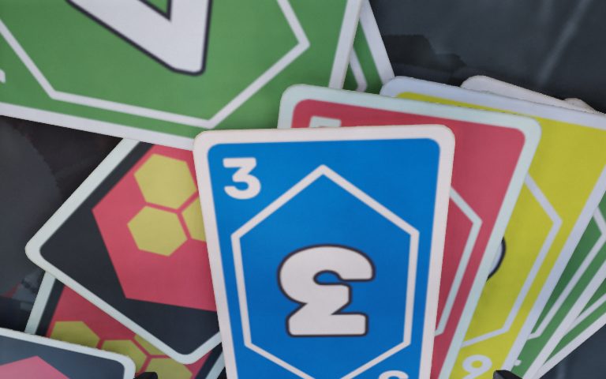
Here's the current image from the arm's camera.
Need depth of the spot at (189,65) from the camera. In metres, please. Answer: 0.104
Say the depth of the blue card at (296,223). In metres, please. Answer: 0.116
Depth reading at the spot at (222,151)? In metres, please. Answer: 0.108
